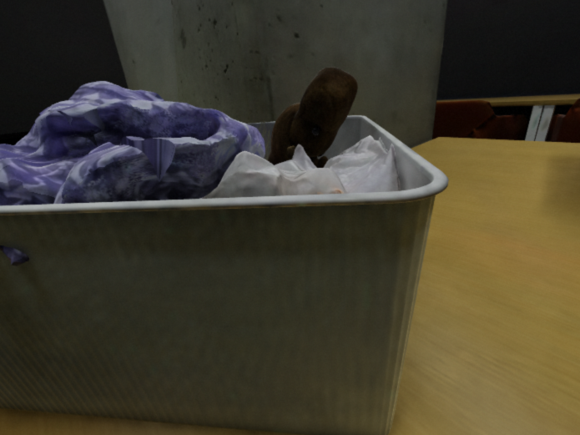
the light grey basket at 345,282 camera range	11.5cm
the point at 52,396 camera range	19.0cm
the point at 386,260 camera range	10.8cm
